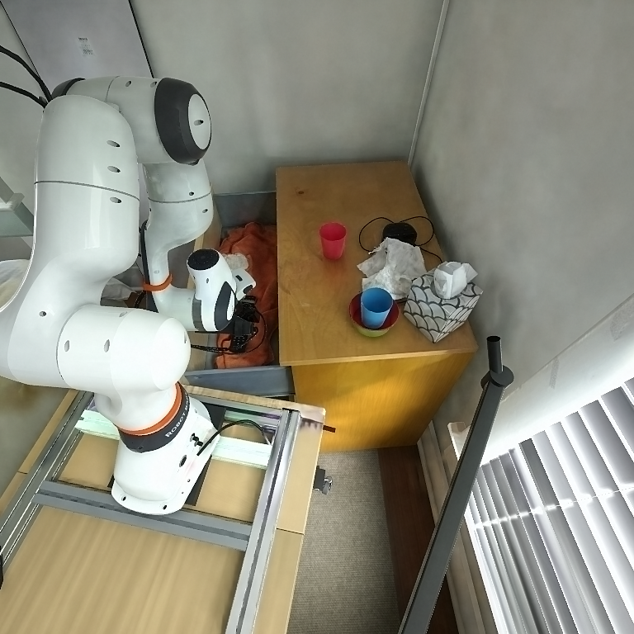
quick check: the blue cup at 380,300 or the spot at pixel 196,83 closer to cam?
the blue cup at 380,300
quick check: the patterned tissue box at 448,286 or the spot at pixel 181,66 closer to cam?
the patterned tissue box at 448,286
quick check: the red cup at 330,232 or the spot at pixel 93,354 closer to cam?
the spot at pixel 93,354
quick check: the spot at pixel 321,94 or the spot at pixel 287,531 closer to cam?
the spot at pixel 287,531
